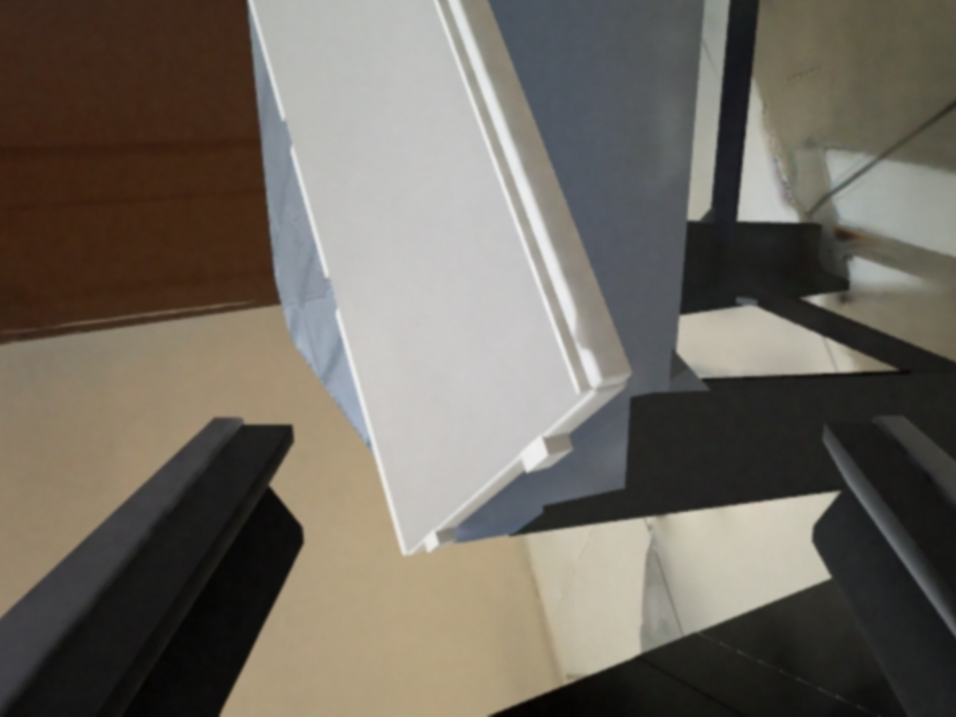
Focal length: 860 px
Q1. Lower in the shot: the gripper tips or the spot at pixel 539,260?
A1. the gripper tips

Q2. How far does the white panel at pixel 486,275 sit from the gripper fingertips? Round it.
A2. 3 inches

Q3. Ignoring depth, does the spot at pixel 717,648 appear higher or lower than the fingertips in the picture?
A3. lower

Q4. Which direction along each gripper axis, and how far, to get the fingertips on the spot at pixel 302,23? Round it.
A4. left 4 inches, up 3 inches, forward 8 inches

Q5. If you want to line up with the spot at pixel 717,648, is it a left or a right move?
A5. right

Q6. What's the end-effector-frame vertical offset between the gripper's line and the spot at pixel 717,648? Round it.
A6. down 10 inches

